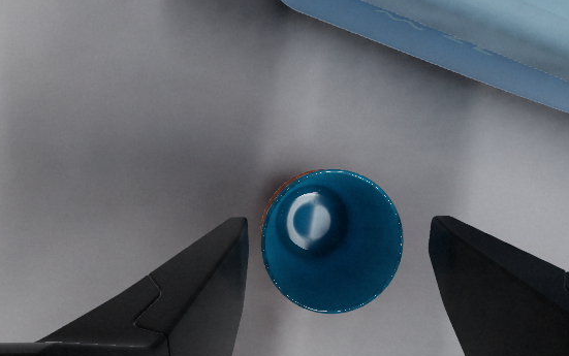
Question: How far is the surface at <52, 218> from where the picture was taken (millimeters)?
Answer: Estimated at 191 millimeters.

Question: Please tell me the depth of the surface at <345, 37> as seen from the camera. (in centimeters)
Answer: 19.7 centimeters.

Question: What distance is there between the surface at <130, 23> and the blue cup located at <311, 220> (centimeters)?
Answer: Best guess: 11.4 centimeters.

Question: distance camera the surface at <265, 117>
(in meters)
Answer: About 0.195 meters.

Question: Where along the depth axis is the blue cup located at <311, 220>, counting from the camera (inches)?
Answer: 6.9 inches from the camera.

